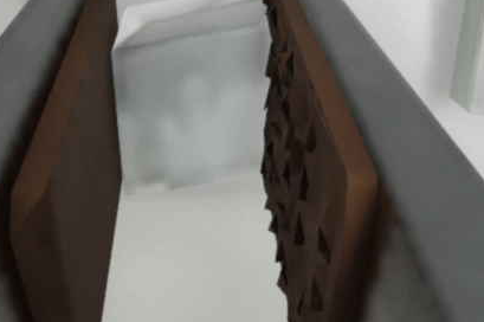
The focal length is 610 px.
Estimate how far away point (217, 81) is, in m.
0.074
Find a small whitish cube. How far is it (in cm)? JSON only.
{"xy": [207, 88], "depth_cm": 7.4}
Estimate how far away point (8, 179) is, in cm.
4.0
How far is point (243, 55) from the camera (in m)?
0.072
